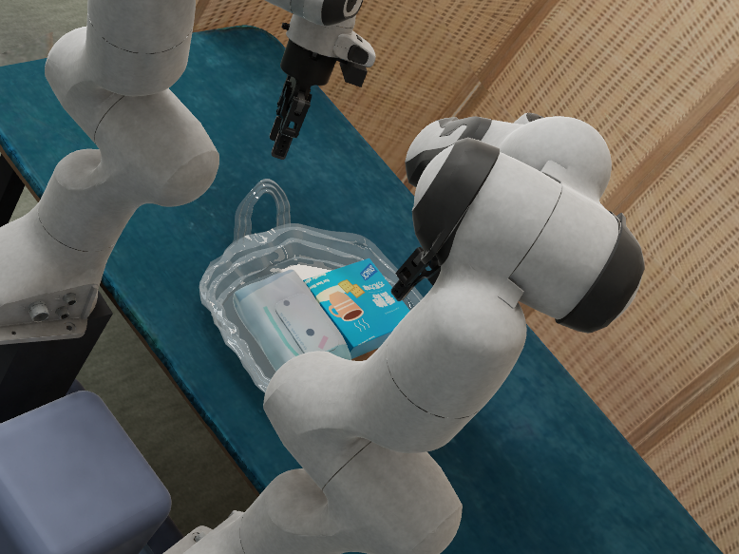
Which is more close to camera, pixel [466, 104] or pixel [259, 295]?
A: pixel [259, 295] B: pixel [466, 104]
A
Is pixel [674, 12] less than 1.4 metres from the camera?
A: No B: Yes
A
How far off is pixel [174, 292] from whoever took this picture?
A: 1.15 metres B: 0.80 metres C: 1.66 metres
C
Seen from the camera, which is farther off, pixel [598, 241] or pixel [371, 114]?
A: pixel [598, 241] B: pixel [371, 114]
B
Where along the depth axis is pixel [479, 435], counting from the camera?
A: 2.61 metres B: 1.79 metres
B
